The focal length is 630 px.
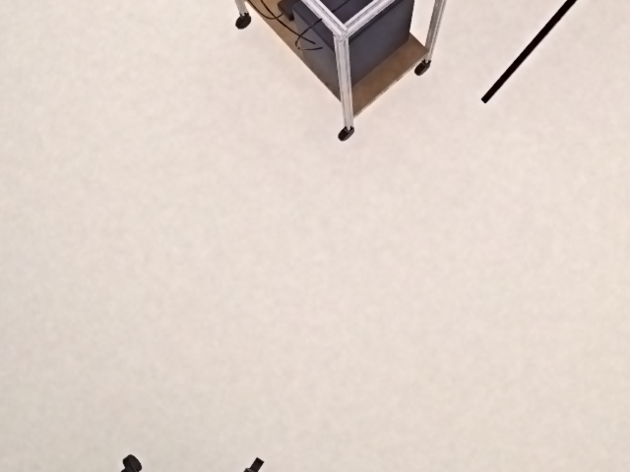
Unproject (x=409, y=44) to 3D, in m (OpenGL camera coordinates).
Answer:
(0.254, 0.519, -1.640)

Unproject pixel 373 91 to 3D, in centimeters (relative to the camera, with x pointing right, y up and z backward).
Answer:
(15.3, 38.2, -163.3)

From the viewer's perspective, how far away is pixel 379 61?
1.611 meters

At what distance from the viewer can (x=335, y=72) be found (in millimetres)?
1479

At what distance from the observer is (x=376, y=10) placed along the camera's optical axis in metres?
1.113

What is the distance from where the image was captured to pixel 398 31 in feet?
4.963

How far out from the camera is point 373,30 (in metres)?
1.382

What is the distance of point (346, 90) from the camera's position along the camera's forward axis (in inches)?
55.20

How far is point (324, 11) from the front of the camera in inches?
43.53

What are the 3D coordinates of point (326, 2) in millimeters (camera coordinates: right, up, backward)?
(18, 526, -1356)

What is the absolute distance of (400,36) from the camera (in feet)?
5.111

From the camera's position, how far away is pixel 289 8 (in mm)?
1640
